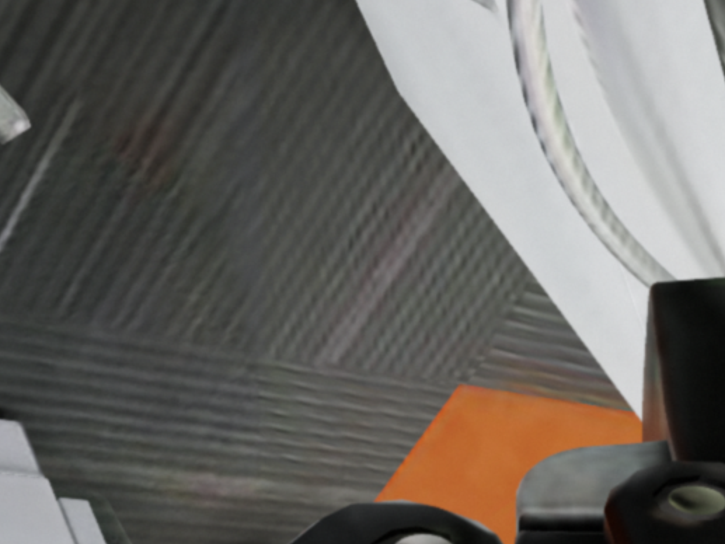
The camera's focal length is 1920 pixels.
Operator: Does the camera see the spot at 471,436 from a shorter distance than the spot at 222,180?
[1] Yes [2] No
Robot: 2
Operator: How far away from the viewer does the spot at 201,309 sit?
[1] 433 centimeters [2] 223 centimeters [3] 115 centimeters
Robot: 3
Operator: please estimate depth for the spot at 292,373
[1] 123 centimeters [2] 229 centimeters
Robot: 1
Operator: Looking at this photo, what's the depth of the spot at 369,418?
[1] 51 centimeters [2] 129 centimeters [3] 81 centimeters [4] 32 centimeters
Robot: 2
